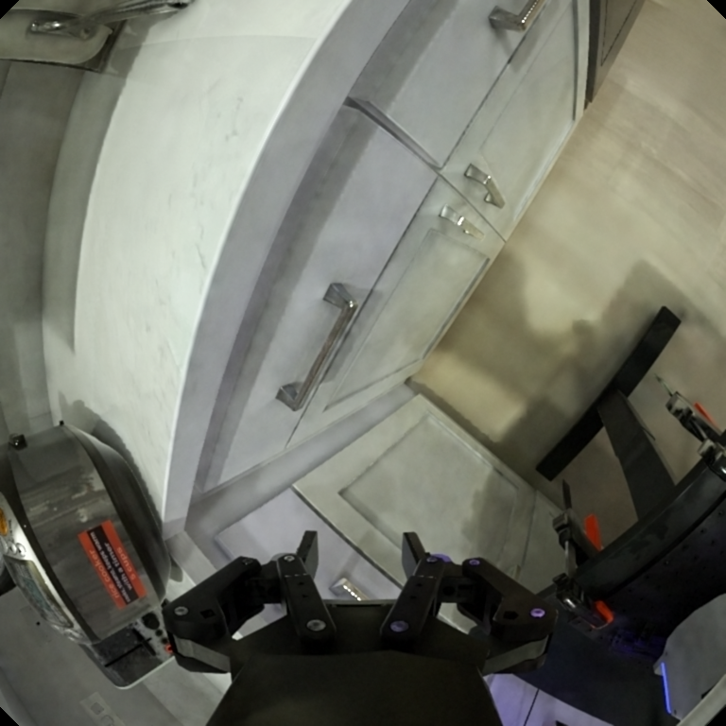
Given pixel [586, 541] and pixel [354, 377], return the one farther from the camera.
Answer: Pixel [354, 377], it's more distant.
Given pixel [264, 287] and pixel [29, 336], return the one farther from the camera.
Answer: Pixel [29, 336], it's more distant.
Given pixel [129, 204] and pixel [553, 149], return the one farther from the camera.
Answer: Pixel [553, 149], it's more distant.
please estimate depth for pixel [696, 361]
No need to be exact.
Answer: It's 67 centimetres away.
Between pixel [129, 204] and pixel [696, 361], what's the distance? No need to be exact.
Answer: approx 125 centimetres
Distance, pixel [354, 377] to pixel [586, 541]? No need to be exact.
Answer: 44 centimetres or so.
